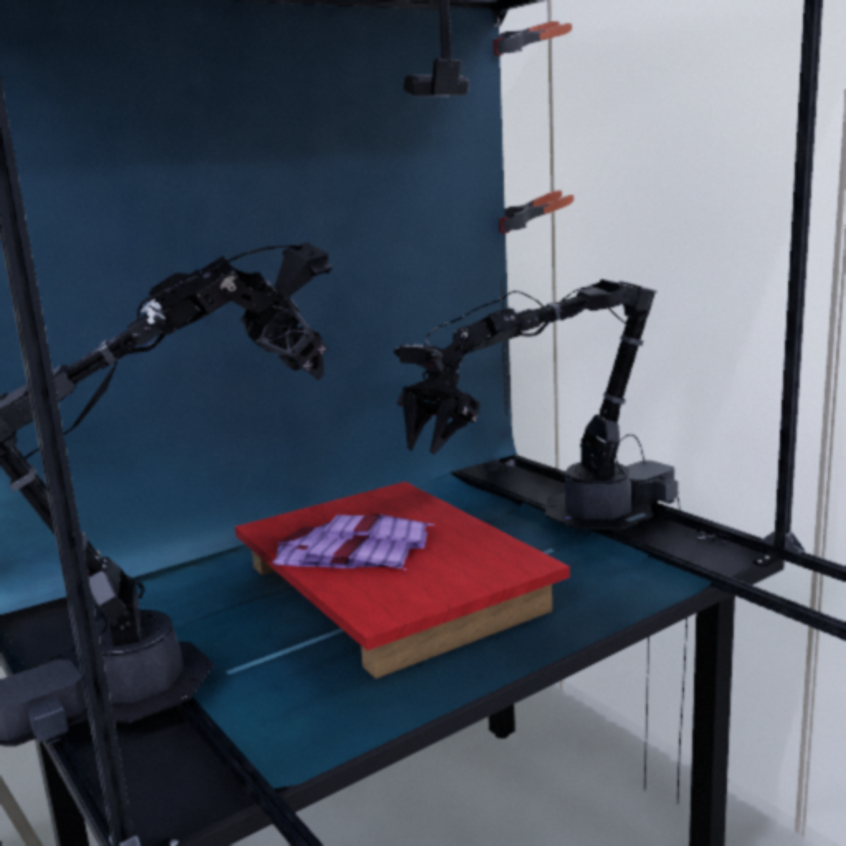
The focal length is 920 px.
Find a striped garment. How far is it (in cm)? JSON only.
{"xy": [361, 534], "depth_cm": 155.5}
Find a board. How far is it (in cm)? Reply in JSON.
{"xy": [493, 565], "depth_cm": 148.3}
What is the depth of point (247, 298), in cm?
121.9
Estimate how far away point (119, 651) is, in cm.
122.9
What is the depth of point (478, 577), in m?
1.446
